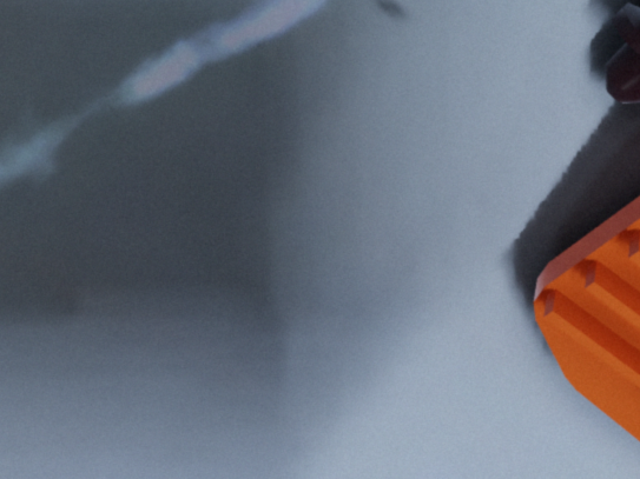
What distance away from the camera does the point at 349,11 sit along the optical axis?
0.450 feet

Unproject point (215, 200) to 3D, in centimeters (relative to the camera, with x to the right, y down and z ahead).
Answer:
(-1.2, -0.4, 14.6)

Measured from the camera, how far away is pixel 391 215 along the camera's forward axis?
14.7 cm

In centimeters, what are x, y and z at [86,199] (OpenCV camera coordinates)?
(-2.7, -0.5, 14.6)

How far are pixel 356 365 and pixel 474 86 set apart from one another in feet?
0.120

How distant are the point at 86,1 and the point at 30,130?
16mm

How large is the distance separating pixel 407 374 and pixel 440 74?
3.7 centimetres

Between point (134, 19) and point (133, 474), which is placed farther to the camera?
point (133, 474)

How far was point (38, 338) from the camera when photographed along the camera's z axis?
15.4 cm

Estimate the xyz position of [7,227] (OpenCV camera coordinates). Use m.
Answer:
(-0.036, -0.001, 0.148)

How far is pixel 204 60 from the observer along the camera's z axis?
139 millimetres

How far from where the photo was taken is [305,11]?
13.7 cm

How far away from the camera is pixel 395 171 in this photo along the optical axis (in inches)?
5.69

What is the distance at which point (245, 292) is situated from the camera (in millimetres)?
151

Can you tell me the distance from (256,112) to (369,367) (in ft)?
0.114

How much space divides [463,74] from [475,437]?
0.046 m

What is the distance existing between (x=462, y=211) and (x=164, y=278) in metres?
0.035

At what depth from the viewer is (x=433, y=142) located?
0.470ft

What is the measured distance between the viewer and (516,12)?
5.40 inches
